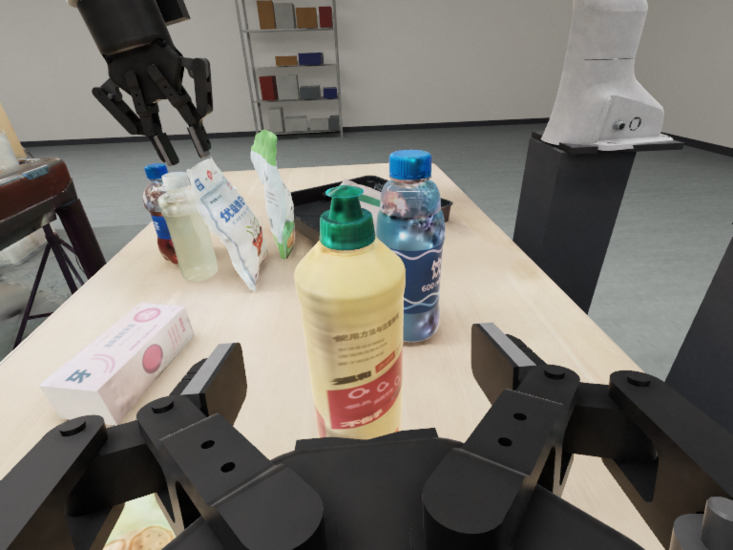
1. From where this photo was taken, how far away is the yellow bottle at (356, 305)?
approx. 7.5 in
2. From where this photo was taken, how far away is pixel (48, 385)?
approx. 13.6 in
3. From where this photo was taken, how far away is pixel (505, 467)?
approx. 2.5 in
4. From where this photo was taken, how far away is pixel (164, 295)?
approx. 21.9 in
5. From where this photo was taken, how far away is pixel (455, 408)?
approx. 14.3 in
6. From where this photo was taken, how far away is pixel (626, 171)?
approx. 28.6 in
